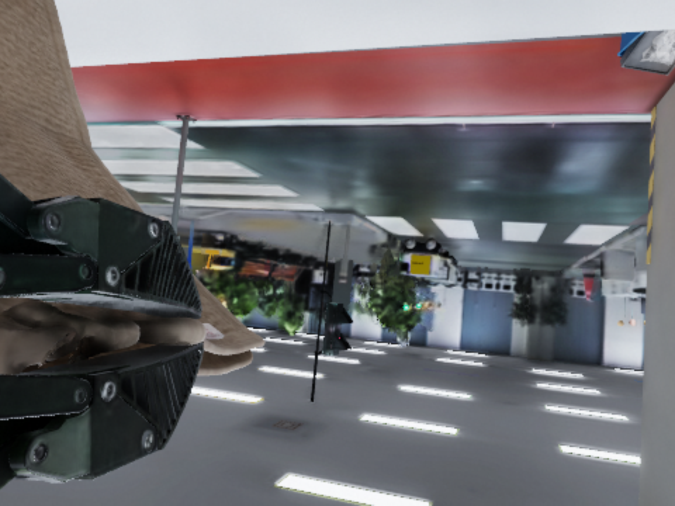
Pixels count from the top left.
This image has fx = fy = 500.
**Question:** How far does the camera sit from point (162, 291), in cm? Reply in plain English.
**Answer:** The estimated depth of point (162, 291) from the camera is 16.0 cm.

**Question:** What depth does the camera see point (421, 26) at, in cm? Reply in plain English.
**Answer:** The distance from the camera to point (421, 26) is 48.2 cm.

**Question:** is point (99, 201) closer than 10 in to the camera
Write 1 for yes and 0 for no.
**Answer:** 1

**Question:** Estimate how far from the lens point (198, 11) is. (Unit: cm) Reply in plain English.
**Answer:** In this image, the depth of point (198, 11) is roughly 50.3 cm.

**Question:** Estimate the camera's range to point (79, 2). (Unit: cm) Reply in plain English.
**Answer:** In this image, the depth of point (79, 2) is roughly 51.1 cm.

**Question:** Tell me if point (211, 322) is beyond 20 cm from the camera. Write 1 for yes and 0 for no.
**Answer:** 1

